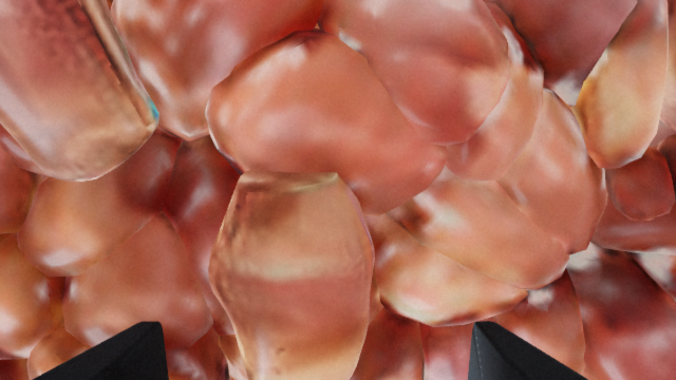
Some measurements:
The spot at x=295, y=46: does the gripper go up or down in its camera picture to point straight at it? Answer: Nudge it up.
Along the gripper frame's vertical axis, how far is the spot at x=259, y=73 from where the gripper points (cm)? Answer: Move the gripper 3.8cm up.
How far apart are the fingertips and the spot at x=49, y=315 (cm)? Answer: About 4.6cm from the spot at x=49, y=315.
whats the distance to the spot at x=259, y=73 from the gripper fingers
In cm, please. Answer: roughly 4.0cm
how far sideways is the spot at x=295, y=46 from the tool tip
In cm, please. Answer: That's 0.3cm to the left.
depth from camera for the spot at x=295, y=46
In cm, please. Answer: Roughly 9.2cm from the viewpoint.
